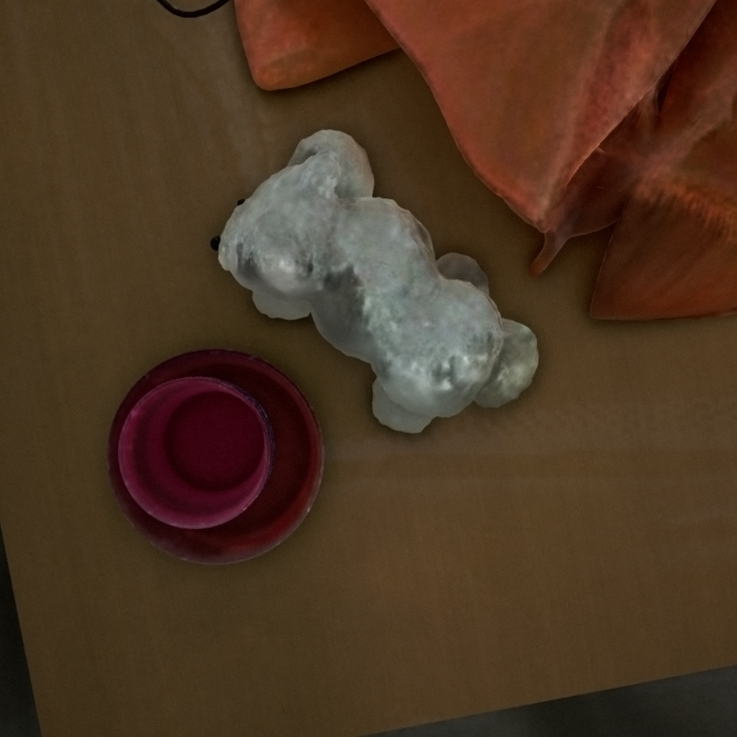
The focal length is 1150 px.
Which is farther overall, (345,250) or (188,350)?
(188,350)

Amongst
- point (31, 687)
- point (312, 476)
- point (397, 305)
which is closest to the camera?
point (397, 305)

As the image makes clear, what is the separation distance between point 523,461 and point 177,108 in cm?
29.1

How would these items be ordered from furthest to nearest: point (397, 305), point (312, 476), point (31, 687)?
point (31, 687) > point (312, 476) > point (397, 305)

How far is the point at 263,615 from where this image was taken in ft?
2.223

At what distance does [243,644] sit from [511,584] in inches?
6.40

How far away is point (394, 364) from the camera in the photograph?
0.607m

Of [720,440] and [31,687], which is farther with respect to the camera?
[31,687]

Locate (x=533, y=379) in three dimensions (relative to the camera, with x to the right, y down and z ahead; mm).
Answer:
(98, 7, 676)

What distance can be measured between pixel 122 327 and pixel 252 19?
19.3 cm

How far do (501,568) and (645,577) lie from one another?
8.6 centimetres

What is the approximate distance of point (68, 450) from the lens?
0.675 metres

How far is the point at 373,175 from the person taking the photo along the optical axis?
26.50 inches

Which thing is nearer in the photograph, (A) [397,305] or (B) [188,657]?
(A) [397,305]

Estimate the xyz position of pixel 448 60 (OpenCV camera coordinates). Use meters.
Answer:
(0.040, -0.154, 0.571)

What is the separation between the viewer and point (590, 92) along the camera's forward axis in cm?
56.8

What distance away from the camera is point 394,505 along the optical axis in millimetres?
677

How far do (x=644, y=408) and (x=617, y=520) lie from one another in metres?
0.068

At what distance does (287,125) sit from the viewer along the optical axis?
0.672 metres

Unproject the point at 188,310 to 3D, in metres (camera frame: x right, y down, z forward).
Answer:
(-0.106, -0.034, 0.674)

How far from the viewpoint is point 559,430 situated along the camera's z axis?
0.677 metres

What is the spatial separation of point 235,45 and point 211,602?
0.328 m

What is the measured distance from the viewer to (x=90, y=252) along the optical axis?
0.673 meters
